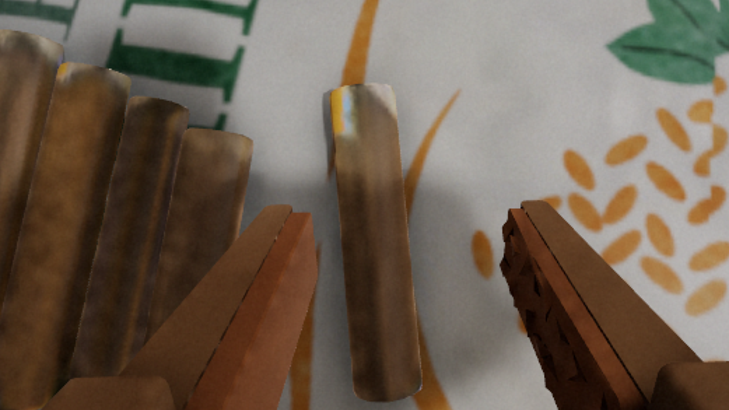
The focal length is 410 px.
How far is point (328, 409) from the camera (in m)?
0.104
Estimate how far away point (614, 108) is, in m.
0.105
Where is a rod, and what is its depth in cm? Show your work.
Location: (391, 340)
Endpoints: (362, 84), (389, 401)
Span in the image = √((389 − 362)² + (401 − 84)²) = 318 px
Real span ≈ 7.5 cm
Distance from the camera = focal length × real span / span in the image = 410 × 7.5 / 318 = 9.7 cm
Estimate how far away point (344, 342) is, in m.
0.105
